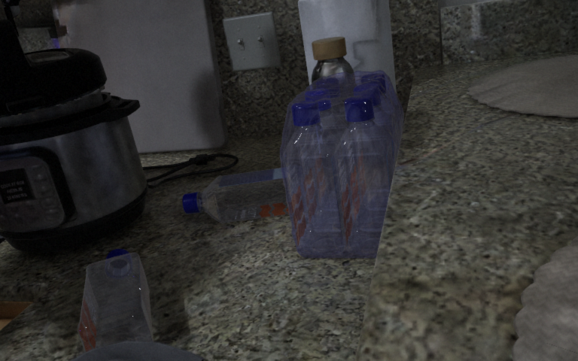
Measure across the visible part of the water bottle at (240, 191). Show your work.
Real size ≈ 7.3 cm
Edge pixels: (238, 173), (244, 220)
Size in pixels = sqrt((244 - 238)^2 + (220 - 173)^2) = 47 px
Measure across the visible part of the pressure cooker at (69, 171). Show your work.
Real size ≈ 18.9 cm
Edge pixels: (64, 115), (77, 246)
Size in pixels = sqrt((77 - 64)^2 + (246 - 115)^2) = 132 px
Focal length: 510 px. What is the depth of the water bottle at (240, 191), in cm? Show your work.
Depth = focal length * real size / size in pixels = 510 * 7.3 / 47 = 79.2 cm
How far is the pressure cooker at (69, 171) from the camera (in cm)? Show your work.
Depth = focal length * real size / size in pixels = 510 * 18.9 / 132 = 73.0 cm
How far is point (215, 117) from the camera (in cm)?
111.0
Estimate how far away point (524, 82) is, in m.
0.777
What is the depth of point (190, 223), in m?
0.784
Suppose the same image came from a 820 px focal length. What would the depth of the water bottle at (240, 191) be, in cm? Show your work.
Depth = focal length * real size / size in pixels = 820 * 7.3 / 47 = 127.4 cm
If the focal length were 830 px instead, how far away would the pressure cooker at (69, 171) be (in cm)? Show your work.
Depth = focal length * real size / size in pixels = 830 * 18.9 / 132 = 118.8 cm
